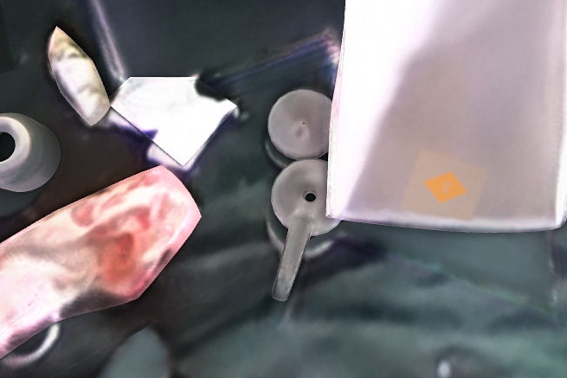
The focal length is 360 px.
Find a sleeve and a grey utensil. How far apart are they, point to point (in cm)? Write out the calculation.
Sleeve: at (23, 176), depth ~ 31.8 cm
Grey utensil: at (284, 188), depth ~ 32.3 cm
Offset in the image plane ~ 22.7 cm
Depth offset = 32.3 - 31.8 = 0.5 cm
Straight-line distance = sqrt(offset in the image plane**2 + depth offset**2) = sqrt(22.7**2 + 0.5**2) = 22.7 cm
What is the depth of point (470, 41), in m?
0.331
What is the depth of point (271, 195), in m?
0.325
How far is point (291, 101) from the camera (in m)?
0.341
